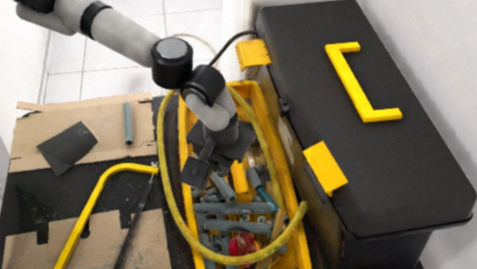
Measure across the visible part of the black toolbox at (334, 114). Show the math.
Real size: about 53.0 cm
Edges: (269, 6), (420, 257)
Size in pixels = sqrt((420 - 269)^2 + (257 - 6)^2) = 293 px
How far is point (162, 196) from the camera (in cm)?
92.6
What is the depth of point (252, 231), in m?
0.83
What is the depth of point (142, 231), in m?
0.87
